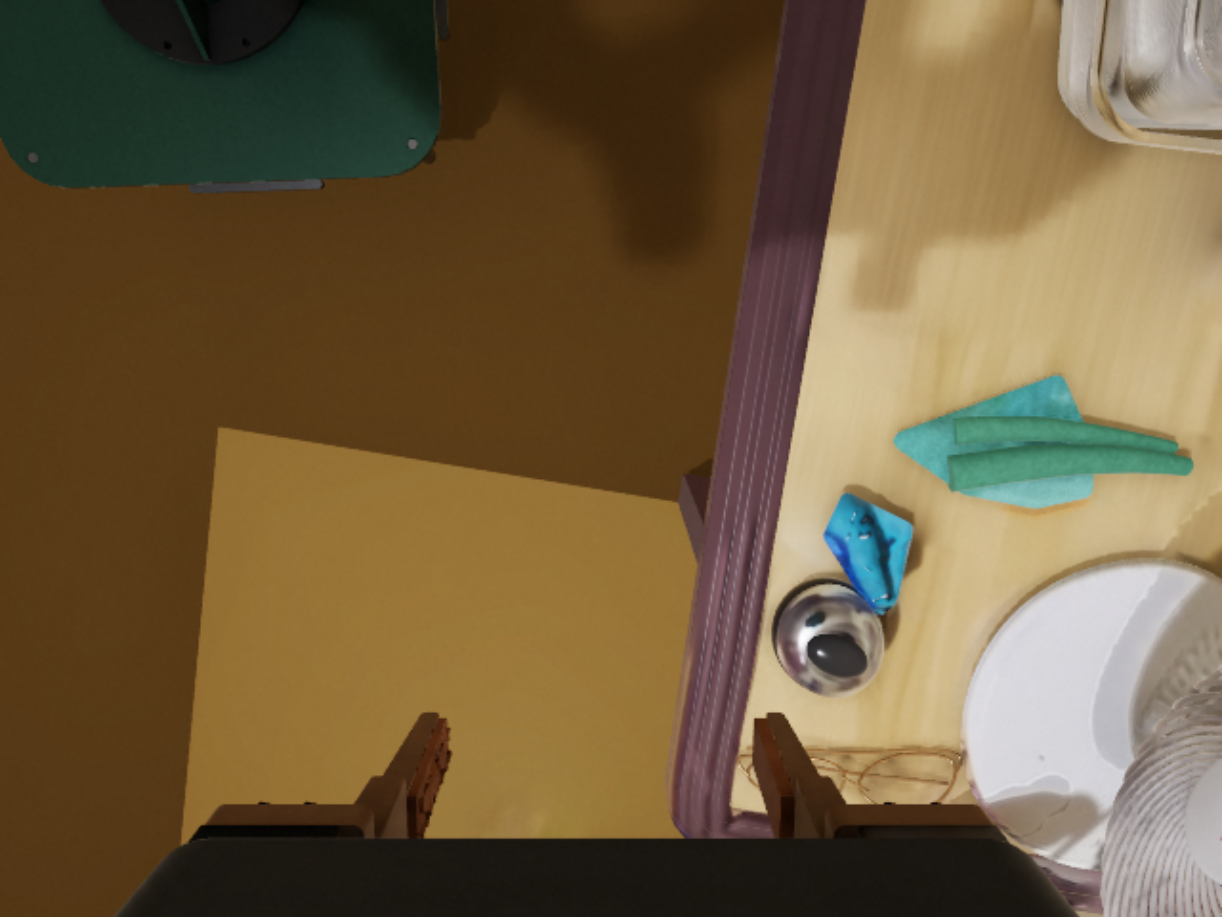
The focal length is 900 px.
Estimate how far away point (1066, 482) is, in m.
0.570
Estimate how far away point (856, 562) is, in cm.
56.5
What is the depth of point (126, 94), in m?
1.008
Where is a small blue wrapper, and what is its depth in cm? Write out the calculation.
Pixel: (865, 558)
Endpoints: (823, 533), (902, 573)
Apparent span = √((902 - 823)² + (573 - 533)²) = 89 px
Real span ≈ 5.7 cm
Depth = focal length · real span / apparent span = 900 · 5.7 / 89 = 57.6 cm
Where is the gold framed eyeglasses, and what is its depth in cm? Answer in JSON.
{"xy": [909, 788], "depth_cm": 60.0}
